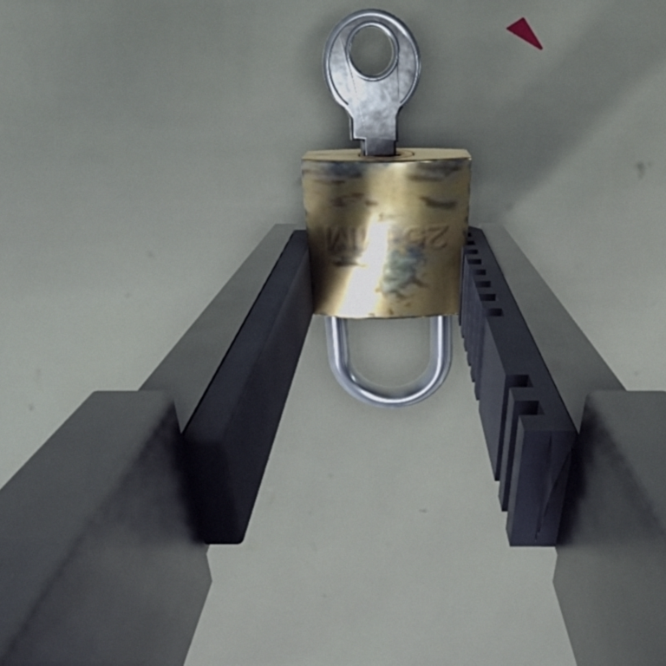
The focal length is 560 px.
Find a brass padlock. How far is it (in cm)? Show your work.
Position in the image: (408, 197)
Edges: (374, 405), (393, 14)
Apparent size = sqrt((393 - 374)^2 + (405 - 14)^2) = 391 px
Actual size ≈ 5.9 cm
Depth = focal length * actual size / apparent size = 560 * 5.9 / 391 = 8.5 cm
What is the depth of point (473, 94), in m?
0.103
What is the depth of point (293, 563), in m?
0.142
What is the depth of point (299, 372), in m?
0.123
